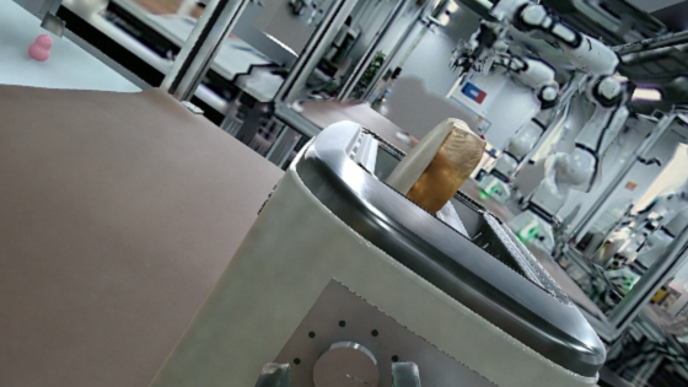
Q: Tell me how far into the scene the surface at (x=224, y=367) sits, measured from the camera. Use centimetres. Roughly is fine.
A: 20 centimeters
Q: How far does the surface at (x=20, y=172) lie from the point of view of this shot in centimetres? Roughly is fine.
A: 42 centimeters
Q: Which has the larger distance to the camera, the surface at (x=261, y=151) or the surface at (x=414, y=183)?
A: The surface at (x=261, y=151)
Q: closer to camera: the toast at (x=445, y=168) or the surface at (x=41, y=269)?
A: The toast at (x=445, y=168)
